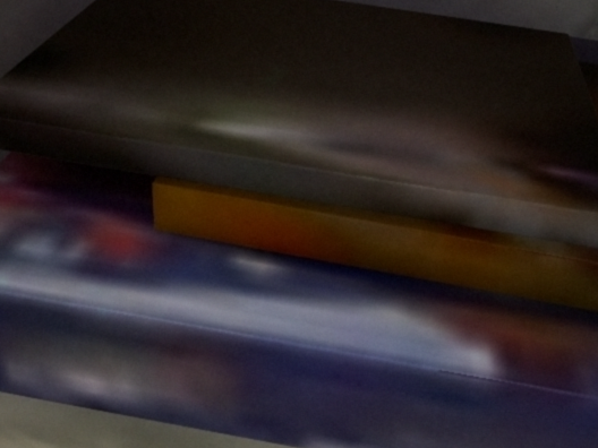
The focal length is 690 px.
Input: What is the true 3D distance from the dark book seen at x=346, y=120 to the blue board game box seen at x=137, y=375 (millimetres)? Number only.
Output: 101
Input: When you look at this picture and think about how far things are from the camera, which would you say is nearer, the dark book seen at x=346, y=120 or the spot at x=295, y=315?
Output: spot at x=295, y=315
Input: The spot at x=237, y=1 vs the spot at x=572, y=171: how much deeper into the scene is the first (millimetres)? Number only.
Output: 89
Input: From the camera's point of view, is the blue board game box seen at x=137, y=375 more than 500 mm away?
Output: No.
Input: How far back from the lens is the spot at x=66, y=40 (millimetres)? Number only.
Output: 249
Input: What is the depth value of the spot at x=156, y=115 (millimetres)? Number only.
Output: 211
